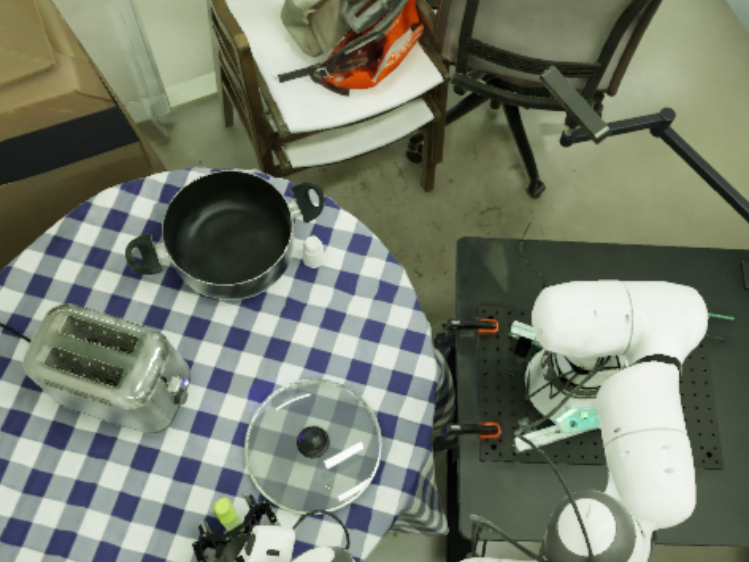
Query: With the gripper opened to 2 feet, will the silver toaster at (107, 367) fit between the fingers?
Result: Yep.
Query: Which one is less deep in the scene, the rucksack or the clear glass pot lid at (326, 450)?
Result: The clear glass pot lid.
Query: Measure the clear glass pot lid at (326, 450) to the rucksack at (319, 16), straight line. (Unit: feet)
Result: 3.5 feet.
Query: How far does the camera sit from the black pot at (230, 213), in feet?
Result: 5.4 feet.
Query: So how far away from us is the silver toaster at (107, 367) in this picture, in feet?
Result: 4.4 feet.
